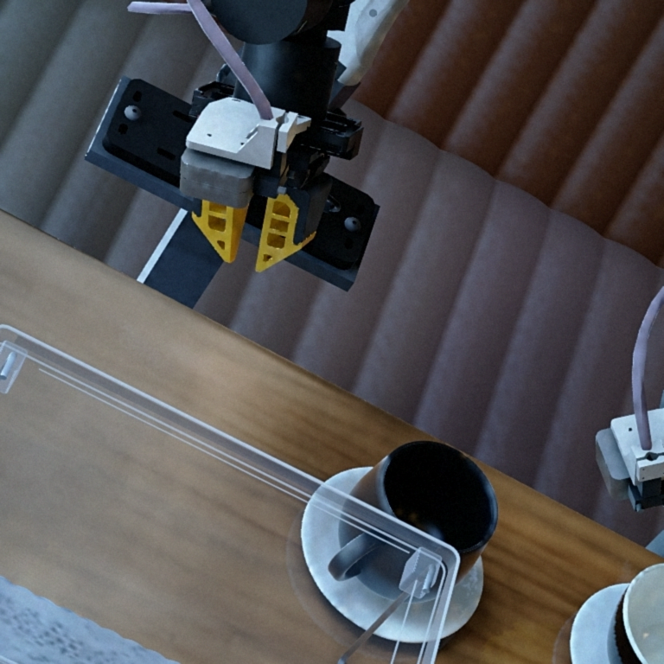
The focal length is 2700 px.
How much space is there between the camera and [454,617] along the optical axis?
5.851 ft

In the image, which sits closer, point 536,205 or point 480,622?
point 480,622

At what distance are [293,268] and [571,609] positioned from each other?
0.62 m

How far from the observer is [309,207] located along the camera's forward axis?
5.224ft

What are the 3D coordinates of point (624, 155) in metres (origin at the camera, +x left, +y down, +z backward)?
(-0.275, -0.166, -2.538)

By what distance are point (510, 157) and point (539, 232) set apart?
8.7 cm

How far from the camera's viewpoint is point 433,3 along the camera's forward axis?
8.187 ft

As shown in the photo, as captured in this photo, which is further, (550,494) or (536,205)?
(536,205)

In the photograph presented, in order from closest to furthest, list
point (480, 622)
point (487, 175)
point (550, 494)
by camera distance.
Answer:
point (480, 622) → point (550, 494) → point (487, 175)

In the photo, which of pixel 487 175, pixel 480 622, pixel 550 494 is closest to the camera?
pixel 480 622

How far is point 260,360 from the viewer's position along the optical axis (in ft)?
6.09

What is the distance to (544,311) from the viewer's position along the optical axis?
246.0 centimetres

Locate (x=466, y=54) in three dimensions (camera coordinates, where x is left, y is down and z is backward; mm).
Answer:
(-125, -258, -2511)

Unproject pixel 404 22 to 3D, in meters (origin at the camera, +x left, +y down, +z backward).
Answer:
(-0.067, -0.286, -2.503)

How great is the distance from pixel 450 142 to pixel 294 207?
970mm

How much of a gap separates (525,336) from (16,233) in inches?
28.55

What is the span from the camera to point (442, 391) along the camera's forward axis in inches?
93.13

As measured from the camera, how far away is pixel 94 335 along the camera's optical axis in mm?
1809

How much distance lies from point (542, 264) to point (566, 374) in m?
0.11

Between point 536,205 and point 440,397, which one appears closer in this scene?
point 440,397

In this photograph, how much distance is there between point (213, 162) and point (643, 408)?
32.4cm

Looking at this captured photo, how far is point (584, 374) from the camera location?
2.44 metres

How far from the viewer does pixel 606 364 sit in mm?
2456
